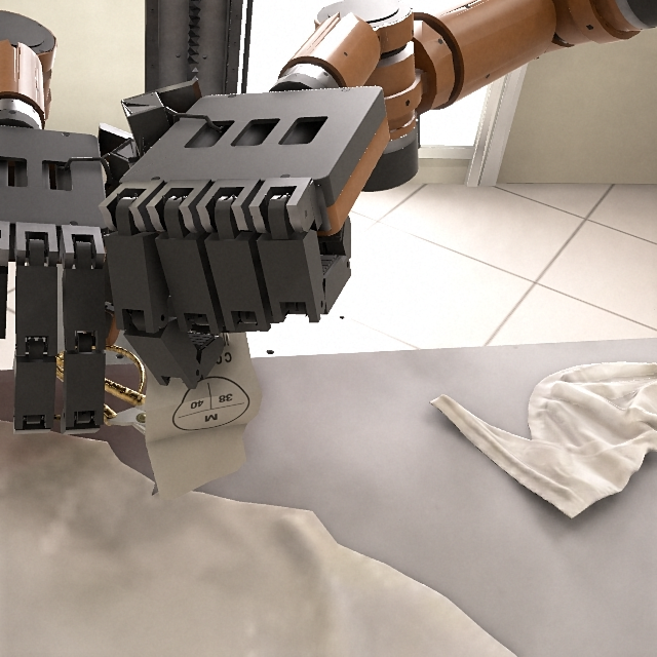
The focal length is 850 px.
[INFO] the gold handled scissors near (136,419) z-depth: 616 millimeters.
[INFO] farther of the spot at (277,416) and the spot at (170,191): The spot at (277,416).
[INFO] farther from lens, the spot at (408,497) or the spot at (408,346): The spot at (408,346).
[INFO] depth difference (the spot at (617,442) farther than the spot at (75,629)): 214 millimeters.
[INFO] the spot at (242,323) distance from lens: 493 millimeters.
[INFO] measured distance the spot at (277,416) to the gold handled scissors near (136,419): 166 millimeters.
